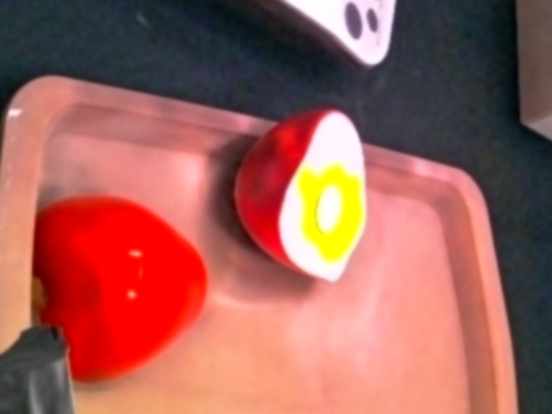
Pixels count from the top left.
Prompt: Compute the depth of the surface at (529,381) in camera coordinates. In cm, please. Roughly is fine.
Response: Looks like 47 cm.

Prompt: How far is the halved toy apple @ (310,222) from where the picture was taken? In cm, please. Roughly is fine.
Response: About 36 cm.

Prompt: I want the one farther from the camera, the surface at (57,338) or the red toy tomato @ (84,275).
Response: The red toy tomato @ (84,275) is more distant.

